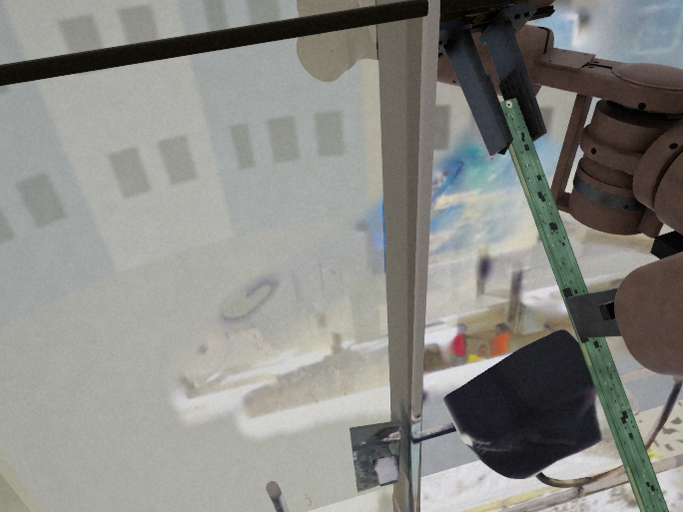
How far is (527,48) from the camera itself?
55.0cm

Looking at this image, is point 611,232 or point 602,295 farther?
point 611,232

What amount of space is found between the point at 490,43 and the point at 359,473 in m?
0.39

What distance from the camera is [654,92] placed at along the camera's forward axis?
19.49 inches

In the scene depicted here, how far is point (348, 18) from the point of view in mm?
265

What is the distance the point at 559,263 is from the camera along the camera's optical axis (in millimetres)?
385

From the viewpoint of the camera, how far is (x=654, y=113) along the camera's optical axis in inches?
20.28

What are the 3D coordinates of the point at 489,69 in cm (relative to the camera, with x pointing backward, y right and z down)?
(-57.3, 15.1, -19.0)

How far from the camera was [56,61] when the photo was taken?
242 mm

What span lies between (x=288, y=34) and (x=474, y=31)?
0.697ft

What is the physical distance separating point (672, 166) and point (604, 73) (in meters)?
0.11

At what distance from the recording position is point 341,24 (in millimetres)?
266

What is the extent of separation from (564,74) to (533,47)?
40mm

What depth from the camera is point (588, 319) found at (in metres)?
0.34

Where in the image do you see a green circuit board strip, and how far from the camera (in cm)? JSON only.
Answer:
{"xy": [595, 354], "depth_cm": 37.9}

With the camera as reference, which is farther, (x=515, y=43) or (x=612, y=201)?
(x=612, y=201)

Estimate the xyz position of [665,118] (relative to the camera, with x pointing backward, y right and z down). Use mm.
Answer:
(-507, 290, -123)

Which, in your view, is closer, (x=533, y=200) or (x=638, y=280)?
(x=638, y=280)
